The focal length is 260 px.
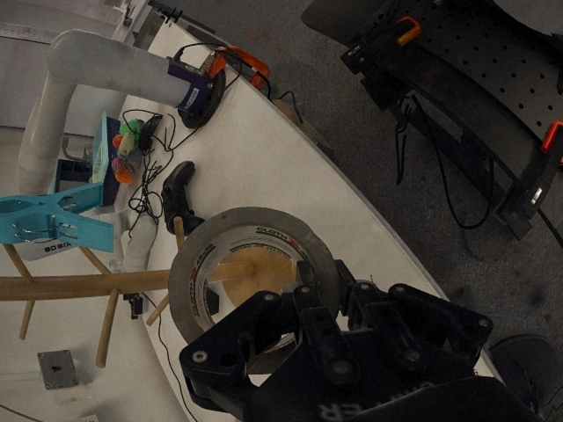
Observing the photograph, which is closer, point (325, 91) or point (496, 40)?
point (496, 40)

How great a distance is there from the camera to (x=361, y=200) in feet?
0.946

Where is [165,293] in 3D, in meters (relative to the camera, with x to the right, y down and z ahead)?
(-0.297, 0.211, 0.591)

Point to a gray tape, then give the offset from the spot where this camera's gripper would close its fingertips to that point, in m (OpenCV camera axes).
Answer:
(212, 234), offset (-0.066, -0.028, -0.017)

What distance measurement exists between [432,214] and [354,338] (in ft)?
3.059

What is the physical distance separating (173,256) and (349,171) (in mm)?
805

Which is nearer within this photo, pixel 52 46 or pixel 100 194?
pixel 100 194

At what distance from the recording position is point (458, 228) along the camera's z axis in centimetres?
78.1

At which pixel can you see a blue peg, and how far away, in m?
(25, 217), 0.117 m

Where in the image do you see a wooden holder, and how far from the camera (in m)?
(112, 284), 0.210 m

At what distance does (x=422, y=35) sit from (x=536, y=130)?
0.540 feet

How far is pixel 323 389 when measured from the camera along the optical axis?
6.4 cm

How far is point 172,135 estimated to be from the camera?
23.05 inches

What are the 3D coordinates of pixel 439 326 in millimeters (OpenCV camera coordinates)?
(81, 59, 105)

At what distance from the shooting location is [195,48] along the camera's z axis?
581mm

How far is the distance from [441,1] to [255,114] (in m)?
0.332

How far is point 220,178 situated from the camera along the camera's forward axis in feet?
1.497

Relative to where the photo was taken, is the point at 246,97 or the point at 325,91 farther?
the point at 325,91

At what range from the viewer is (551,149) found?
5.08 inches

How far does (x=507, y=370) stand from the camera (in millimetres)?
550
